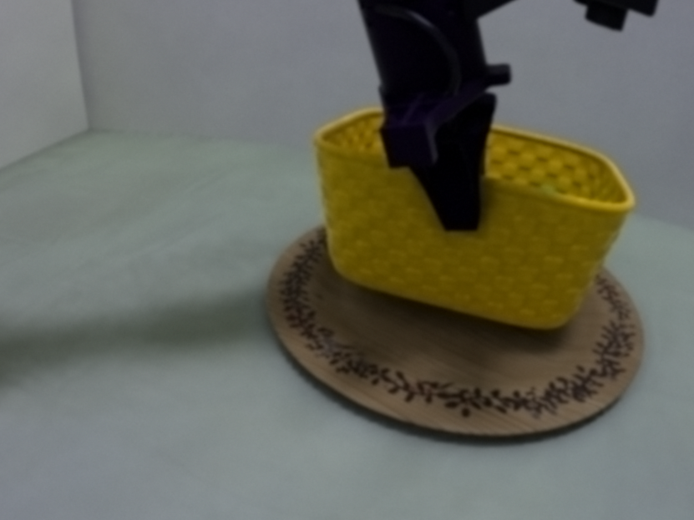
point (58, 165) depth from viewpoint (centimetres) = 71.0
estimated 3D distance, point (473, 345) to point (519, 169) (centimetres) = 17.5
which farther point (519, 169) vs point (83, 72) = point (83, 72)
